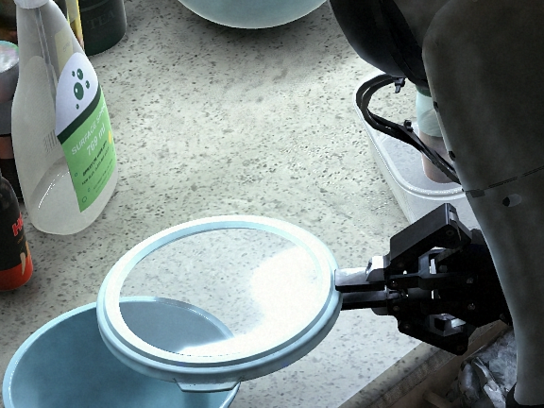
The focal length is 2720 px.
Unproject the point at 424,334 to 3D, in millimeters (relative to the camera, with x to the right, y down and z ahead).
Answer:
(116, 100, 2073)

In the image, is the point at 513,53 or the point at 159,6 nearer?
the point at 513,53

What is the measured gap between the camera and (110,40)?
254.1 centimetres

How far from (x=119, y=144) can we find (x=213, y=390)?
49.2 cm

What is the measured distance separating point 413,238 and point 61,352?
304 millimetres

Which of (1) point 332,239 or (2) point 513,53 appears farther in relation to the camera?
(1) point 332,239

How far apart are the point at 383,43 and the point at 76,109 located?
68.6 cm

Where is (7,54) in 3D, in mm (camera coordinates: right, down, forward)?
(-225, -127, 2316)

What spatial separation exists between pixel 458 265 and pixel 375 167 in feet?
1.126

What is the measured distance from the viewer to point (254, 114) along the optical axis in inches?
96.22

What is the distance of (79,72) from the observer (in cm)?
228.6

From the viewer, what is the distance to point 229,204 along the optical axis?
2.347 metres

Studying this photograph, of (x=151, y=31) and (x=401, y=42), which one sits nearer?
(x=401, y=42)

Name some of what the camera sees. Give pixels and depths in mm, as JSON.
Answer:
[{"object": "spray bottle", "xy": [53, 65], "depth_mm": 2253}, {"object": "round lid", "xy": [173, 278], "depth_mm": 2083}]

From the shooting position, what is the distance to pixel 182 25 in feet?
8.415

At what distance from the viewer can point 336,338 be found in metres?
2.197

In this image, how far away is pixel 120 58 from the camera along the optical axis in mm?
2535

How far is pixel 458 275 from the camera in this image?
203.2cm
